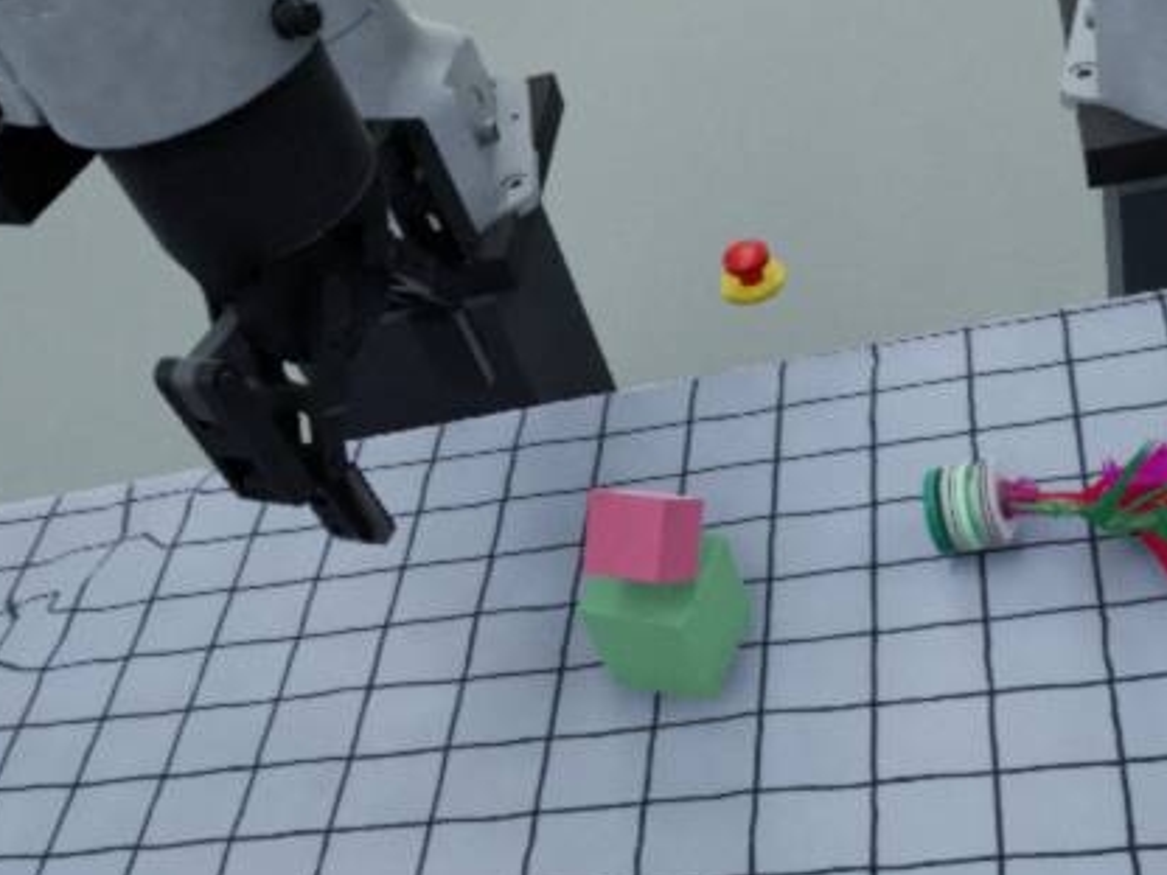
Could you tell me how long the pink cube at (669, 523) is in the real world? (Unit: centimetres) 4.7
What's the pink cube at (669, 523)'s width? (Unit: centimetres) 3.4
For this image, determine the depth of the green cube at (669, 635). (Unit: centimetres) 58.2
